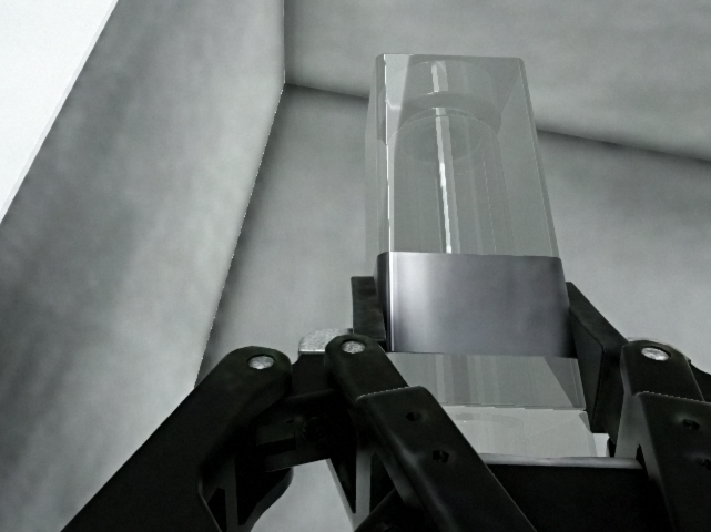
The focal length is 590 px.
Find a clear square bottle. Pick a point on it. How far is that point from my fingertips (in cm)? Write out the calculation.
Where the fingertips would meet: pixel (457, 305), depth ~ 16.8 cm
Clear square bottle: pixel (478, 297), depth ~ 14.6 cm
Ahead = object depth - fingertip depth = 14.6 - 16.8 = -2.2 cm
Right of the fingertips ~ 0.0 cm
Down from the fingertips ~ -0.6 cm
Distance = sqrt(ahead**2 + right**2 + down**2) = sqrt((-2.2)**2 + 0.0**2 + (-0.6)**2) = 2.3 cm
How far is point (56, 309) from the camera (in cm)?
8.5
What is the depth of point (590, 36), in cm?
19.8
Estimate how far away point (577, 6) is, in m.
0.189
